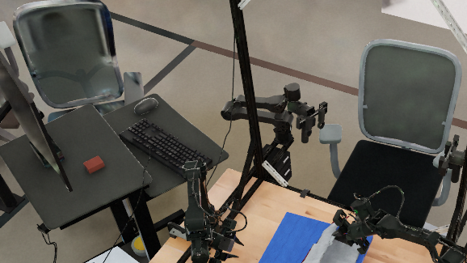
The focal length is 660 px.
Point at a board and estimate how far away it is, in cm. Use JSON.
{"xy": [300, 241], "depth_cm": 253.3}
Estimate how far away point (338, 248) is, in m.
2.496
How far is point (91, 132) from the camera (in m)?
2.904
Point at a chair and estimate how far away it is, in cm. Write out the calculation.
Location: (84, 31)
Endpoints: (30, 74), (113, 37)
Size in the image = √((113 − 30)² + (74 − 37)²) = 91 px
Physical size ≈ 48.6 cm
Depth = focal length × physical size ÷ size in the image = 660 × 48.6 ÷ 91 = 352.5 cm
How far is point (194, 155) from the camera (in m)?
2.893
